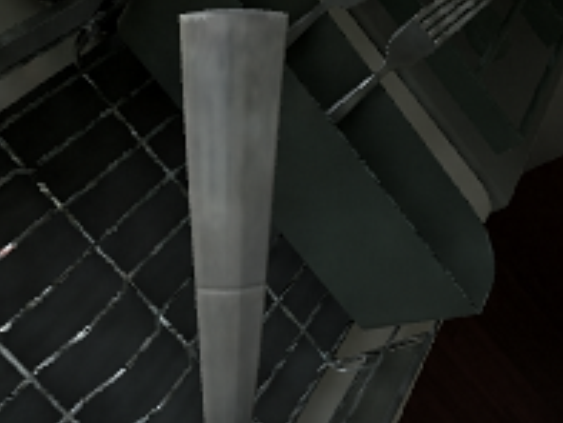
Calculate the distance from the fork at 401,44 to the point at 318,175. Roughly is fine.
10 cm
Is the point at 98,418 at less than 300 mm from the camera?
no
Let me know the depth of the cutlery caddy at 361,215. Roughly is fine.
44 cm
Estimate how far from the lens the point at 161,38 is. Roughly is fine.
44 cm
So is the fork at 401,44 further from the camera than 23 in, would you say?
no
